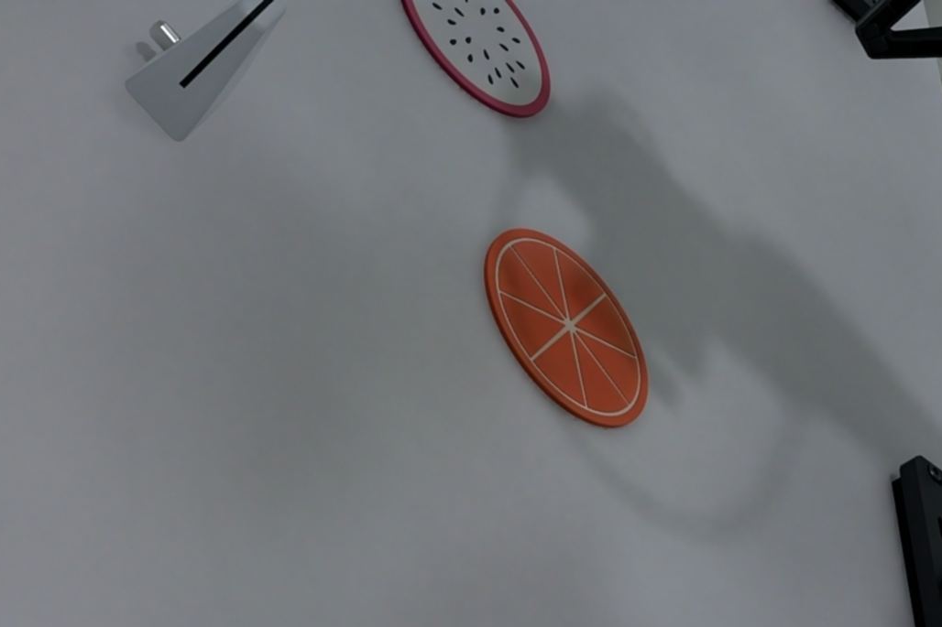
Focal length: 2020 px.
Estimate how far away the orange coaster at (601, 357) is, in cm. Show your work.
Physical size ≈ 9.9 cm
Opposite edges: (502, 233), (629, 423)
Size in pixels = √((629 − 502)² + (423 − 233)²) = 229 px
Distance = focal length × physical size / size in pixels = 2020 × 9.9 / 229 = 87.3 cm
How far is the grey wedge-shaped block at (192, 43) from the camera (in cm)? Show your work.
Physical size ≈ 3.7 cm
Opposite edges: (160, 20), (241, 78)
Size in pixels = √((241 − 160)² + (78 − 20)²) = 100 px
Distance = focal length × physical size / size in pixels = 2020 × 3.7 / 100 = 74.7 cm
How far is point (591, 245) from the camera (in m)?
0.935
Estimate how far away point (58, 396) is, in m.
0.632
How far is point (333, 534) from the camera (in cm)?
69.4
